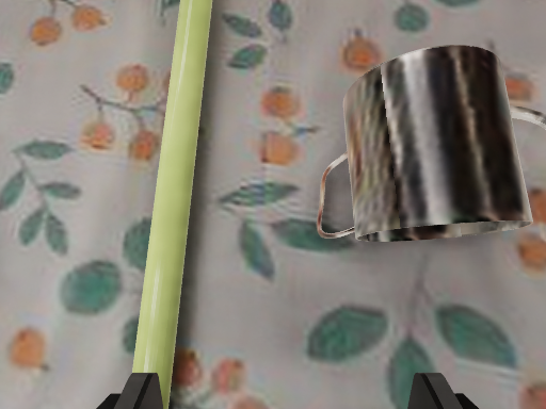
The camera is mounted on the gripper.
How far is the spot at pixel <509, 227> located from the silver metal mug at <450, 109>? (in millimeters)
The distance is about 71 mm.

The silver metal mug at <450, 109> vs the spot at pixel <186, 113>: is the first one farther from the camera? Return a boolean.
False

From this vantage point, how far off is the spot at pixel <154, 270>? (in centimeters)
Roughly 17.2 cm from the viewpoint.

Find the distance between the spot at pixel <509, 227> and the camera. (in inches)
About 6.3 in.

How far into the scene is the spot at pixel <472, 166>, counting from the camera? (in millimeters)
The spot at pixel <472, 166> sits about 127 mm away.

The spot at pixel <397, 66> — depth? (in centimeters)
Approximately 14.3 cm.

